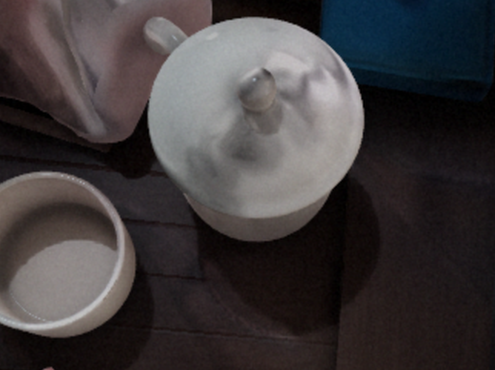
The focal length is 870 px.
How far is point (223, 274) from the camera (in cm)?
46.9
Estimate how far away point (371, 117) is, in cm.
49.0
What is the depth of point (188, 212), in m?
0.474
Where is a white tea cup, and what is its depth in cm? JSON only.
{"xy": [60, 263], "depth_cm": 45.6}
